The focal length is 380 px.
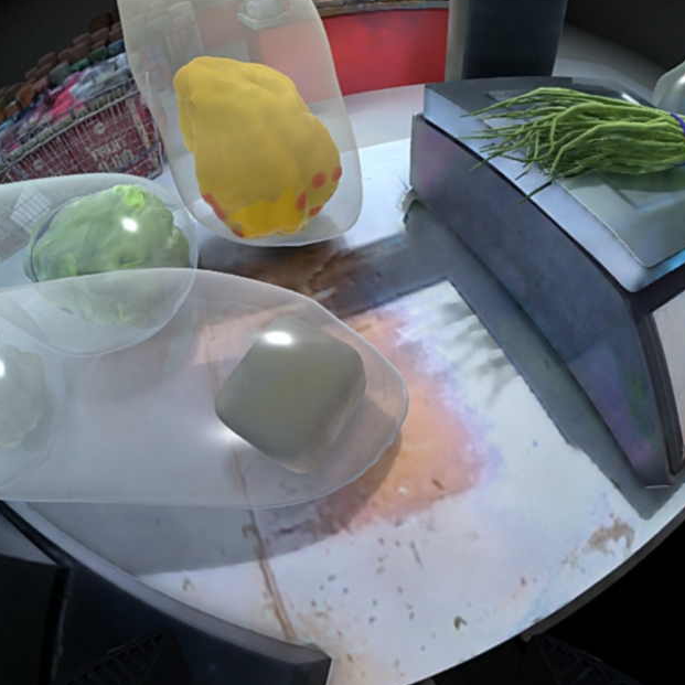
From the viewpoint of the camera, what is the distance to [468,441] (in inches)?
11.37

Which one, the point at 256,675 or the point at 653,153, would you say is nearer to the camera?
the point at 256,675

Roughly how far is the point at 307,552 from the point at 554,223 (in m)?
0.32

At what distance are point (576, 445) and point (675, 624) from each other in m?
0.50

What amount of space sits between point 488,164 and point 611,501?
1.039ft

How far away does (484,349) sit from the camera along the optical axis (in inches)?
13.13

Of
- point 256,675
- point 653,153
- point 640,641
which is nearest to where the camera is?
point 256,675

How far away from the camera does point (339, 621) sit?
0.22 metres

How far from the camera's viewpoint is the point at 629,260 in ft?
0.64

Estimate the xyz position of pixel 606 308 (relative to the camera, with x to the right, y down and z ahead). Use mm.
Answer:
(193, -27, 230)

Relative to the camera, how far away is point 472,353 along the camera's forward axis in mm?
332

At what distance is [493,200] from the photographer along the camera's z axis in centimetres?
31.6

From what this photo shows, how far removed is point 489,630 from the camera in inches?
8.06

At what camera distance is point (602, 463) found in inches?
10.17

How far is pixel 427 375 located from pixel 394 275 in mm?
123

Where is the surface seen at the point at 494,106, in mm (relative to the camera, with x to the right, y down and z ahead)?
(116, -188, 241)

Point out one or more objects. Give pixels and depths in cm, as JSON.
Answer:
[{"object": "shopping trolley", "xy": [142, 153], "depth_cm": 137.9}, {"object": "clear bag", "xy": [213, 56], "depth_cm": 25.4}]

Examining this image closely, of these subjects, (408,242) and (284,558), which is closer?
(284,558)
